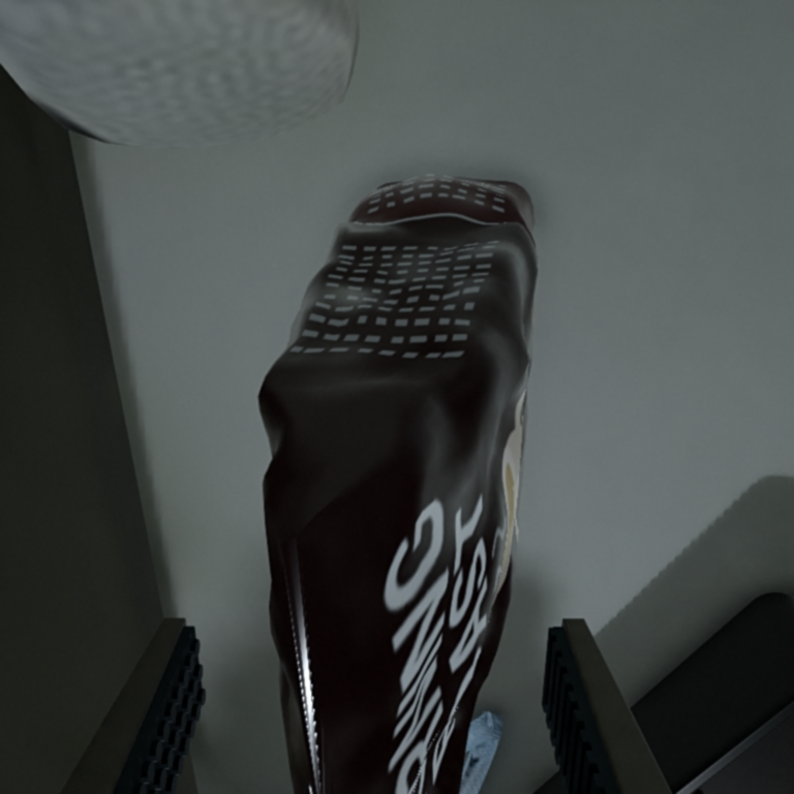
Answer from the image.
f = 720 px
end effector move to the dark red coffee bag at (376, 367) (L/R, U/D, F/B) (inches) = 0.0 right, then 2.3 up, then 0.2 forward
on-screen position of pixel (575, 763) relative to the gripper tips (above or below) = below
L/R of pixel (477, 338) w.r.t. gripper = right
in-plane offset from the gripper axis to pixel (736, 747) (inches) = 5.9 right, then 5.8 down
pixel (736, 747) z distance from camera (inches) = 12.1
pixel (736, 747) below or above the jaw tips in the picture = below
